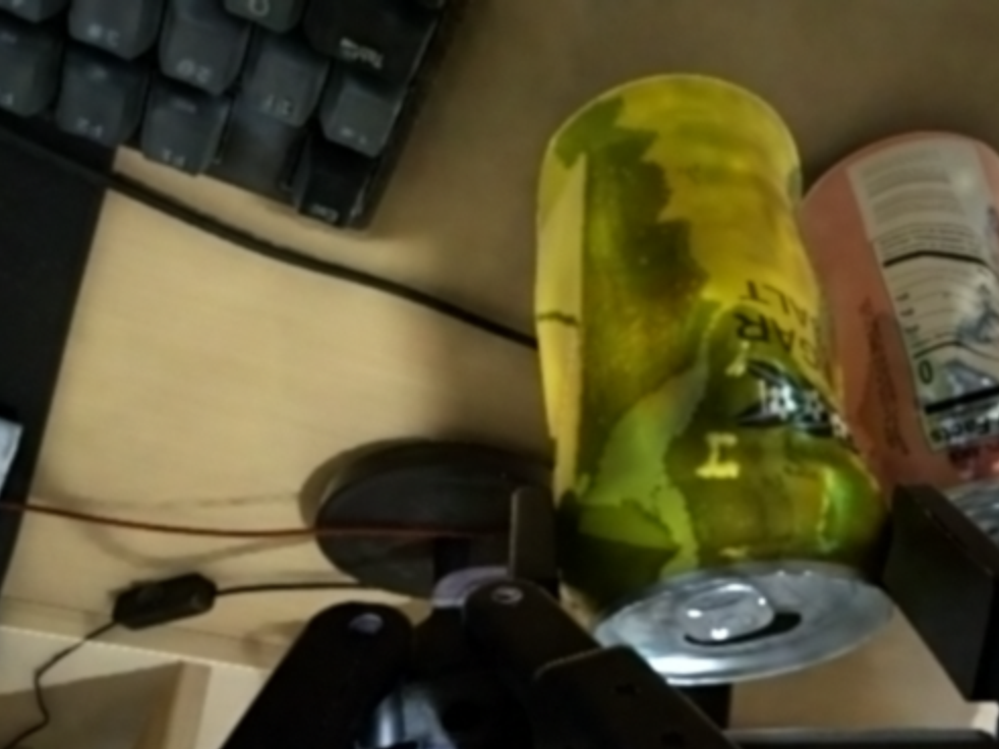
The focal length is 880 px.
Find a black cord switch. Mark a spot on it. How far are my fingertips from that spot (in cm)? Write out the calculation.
Where the fingertips would meet: at (713, 520), depth ≈ 16.9 cm
Black cord switch: at (180, 599), depth ≈ 46.1 cm
Ahead = object depth − fingertip depth = 46.1 − 16.9 = 29.2 cm
Right of the fingertips ≈ -21.5 cm
Down from the fingertips ≈ 6.8 cm
Total distance = √(ahead² + right² + down²) = √(29.2² + (-21.5)² + 6.8²) = 36.9 cm
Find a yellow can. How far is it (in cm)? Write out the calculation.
Location: (639, 212)
Opposite edges: (682, 75), (737, 679)
Size in pixels = √((737 − 682)² + (679 − 75)²) = 606 px
Physical size ≈ 12.4 cm
Distance from the camera = focal length × physical size / size in pixels = 880 × 12.4 / 606 = 18.0 cm
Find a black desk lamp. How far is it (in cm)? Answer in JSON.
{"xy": [414, 481], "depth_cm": 37.0}
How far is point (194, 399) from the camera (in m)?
0.354
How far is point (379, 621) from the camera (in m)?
0.113
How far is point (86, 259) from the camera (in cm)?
29.0
